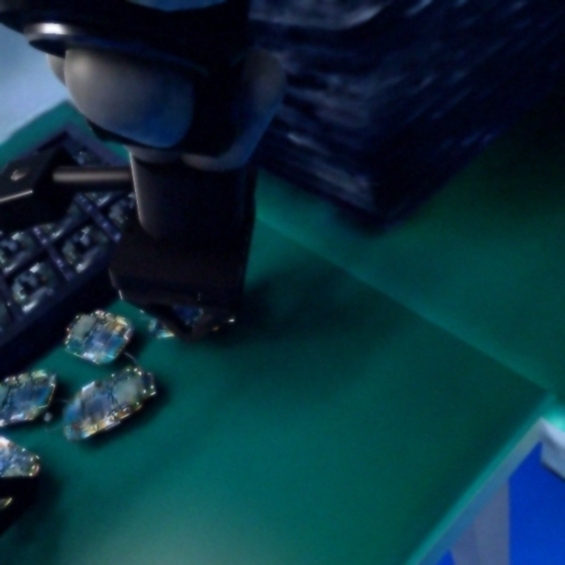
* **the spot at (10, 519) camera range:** 10.8 in.
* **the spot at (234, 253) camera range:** 10.3 in.
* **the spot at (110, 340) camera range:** 14.5 in.
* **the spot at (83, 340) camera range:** 15.0 in.
